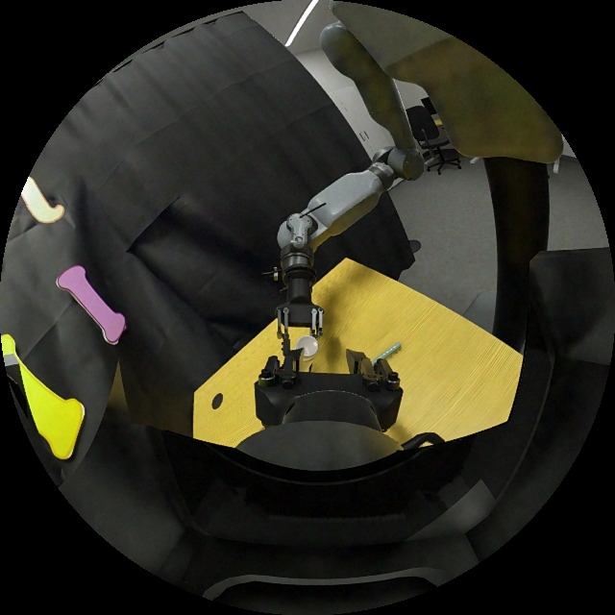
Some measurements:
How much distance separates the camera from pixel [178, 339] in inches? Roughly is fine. Roughly 31 in.
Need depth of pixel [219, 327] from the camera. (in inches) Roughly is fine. Roughly 43 in.
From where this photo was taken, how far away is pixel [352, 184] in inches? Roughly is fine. Roughly 17 in.
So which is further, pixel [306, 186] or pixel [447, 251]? Pixel [447, 251].
